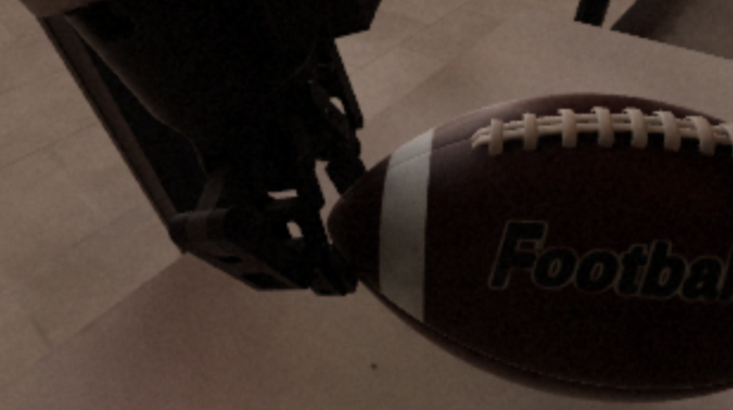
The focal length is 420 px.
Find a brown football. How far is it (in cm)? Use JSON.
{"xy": [693, 226], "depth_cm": 14.5}
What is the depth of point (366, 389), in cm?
27.5
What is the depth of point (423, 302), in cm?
18.0
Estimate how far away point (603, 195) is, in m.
0.151
